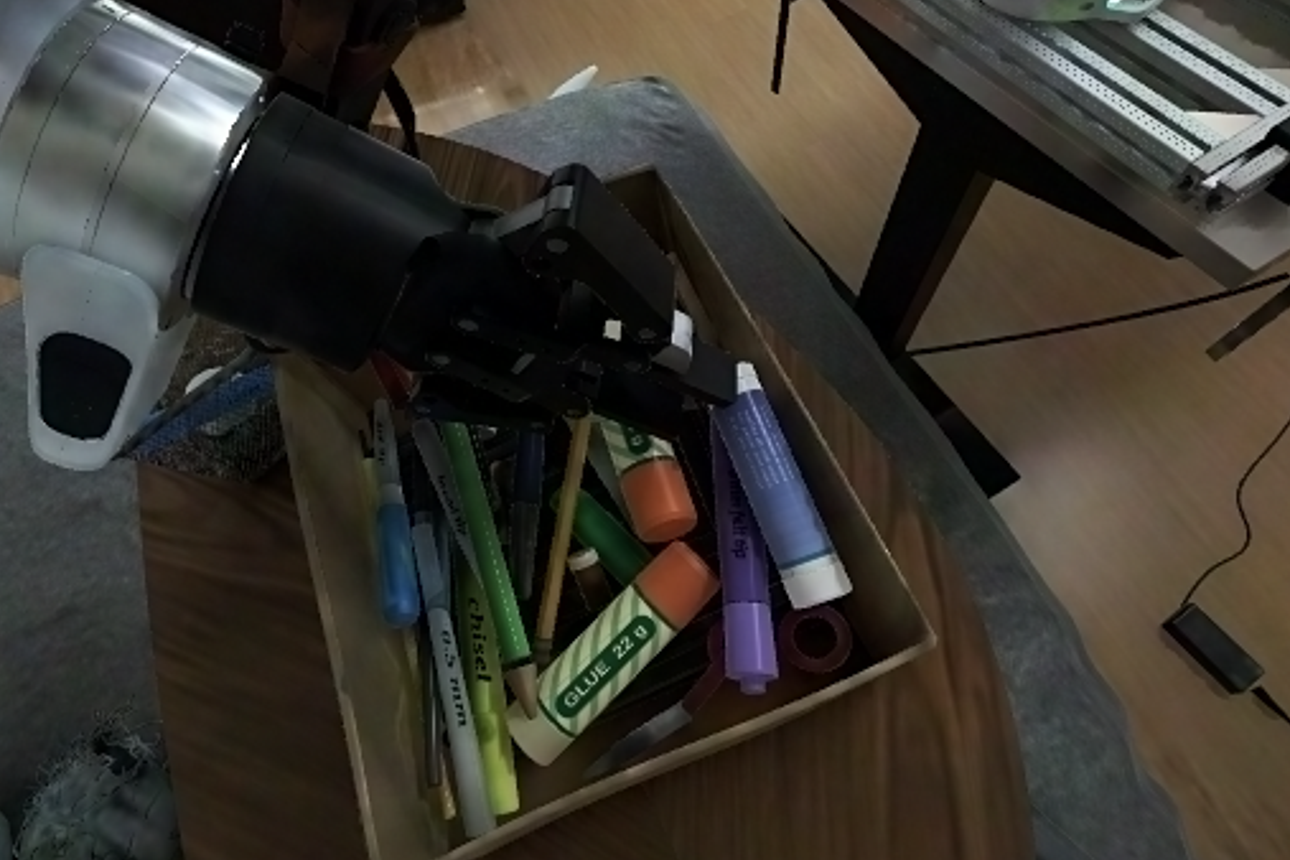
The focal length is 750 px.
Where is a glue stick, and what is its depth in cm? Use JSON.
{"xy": [586, 675], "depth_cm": 29.4}
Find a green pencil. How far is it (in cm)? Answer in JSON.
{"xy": [477, 510], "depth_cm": 32.7}
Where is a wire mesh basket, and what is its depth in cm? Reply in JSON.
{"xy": [268, 451], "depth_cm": 42.7}
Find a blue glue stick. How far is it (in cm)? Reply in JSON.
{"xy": [807, 535], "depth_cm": 27.4}
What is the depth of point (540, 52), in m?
1.89
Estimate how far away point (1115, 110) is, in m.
0.60
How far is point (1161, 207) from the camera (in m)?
0.60
